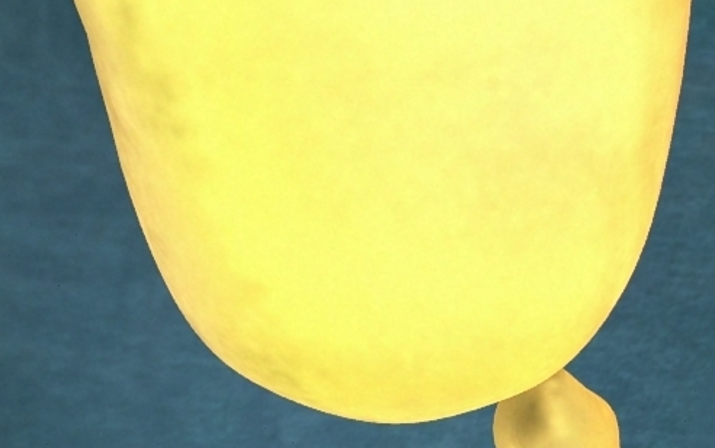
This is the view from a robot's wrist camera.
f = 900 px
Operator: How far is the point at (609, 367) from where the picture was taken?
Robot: 307 millimetres
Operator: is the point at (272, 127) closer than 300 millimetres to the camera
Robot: yes
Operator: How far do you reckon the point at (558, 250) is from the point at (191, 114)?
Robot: 59 millimetres
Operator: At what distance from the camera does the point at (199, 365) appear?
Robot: 302 millimetres
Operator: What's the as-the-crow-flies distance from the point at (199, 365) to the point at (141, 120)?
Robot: 178 millimetres
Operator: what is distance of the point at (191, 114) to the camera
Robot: 130 millimetres
